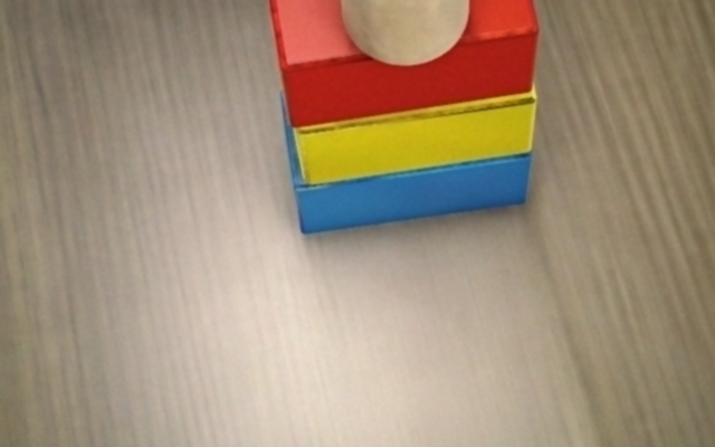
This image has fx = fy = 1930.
As the crow flies, the yellow block at (494,126) to the point at (170,112) is 10.4 cm.
Measured point to point, the blue block at (315,214) and the point at (647,293) are 9.0 cm apart.
The straight-line distance between the point at (692,321) and the point at (59,321) is 16.7 cm.
The camera depth at the yellow block at (494,126) is 47.8 cm.
A straight line from the point at (95,323) to the point at (449,418) would be 9.7 cm long.
The distance between the lens and the point at (449,418) is 49.8 cm.
